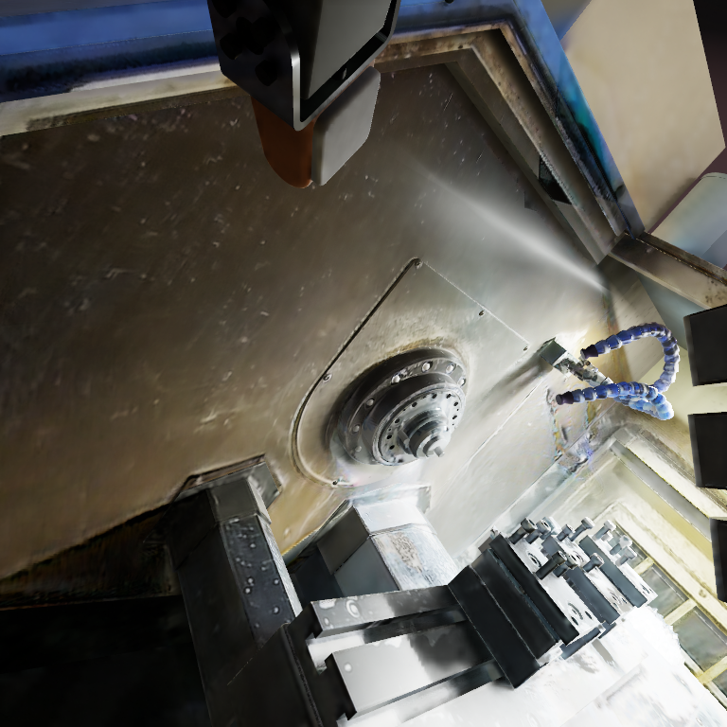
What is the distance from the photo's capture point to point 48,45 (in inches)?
9.03

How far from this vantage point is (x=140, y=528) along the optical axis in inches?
21.59

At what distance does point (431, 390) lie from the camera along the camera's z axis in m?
0.569

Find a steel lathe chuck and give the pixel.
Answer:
(414,412)

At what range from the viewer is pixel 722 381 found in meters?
0.172

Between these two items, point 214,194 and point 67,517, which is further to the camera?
point 67,517

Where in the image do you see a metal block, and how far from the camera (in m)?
[540, 619], 0.389 m

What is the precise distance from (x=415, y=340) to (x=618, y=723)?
18.61 inches

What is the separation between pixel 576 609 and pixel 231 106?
487mm

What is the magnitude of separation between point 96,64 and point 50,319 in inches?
7.63

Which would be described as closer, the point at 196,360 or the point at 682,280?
the point at 196,360

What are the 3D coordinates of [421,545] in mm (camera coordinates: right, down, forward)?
(93, 292, 744)

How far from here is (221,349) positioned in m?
0.447

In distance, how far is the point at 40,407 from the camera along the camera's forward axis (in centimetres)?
39.5

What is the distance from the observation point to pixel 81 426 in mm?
426

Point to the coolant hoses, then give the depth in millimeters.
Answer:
(595, 379), 682 millimeters

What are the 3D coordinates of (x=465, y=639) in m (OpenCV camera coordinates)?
(0.087, 0.236, 0.397)

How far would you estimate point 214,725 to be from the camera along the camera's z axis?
1.428ft

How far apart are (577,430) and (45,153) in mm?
1038

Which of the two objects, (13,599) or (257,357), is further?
(13,599)
